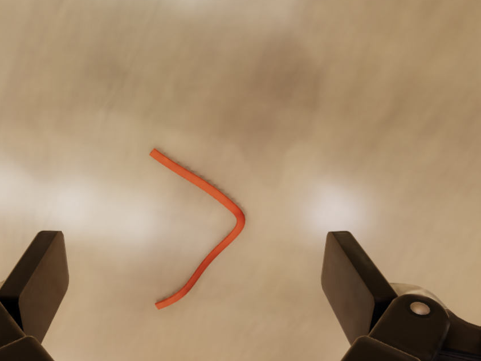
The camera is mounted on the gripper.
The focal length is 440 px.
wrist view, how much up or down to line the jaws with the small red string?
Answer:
0.7 inches up
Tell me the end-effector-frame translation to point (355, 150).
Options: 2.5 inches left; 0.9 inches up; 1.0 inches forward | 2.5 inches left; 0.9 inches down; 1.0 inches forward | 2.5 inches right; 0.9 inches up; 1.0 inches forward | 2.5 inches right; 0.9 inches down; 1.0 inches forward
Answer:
2.5 inches right; 0.9 inches up; 1.0 inches forward
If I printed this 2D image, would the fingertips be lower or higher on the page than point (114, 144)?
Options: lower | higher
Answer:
lower
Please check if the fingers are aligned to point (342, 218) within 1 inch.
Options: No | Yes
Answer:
No
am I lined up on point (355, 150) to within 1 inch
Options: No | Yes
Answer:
No
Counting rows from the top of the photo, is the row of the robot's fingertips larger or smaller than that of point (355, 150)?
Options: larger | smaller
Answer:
larger
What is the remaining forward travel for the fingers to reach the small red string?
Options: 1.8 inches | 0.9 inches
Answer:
0.9 inches
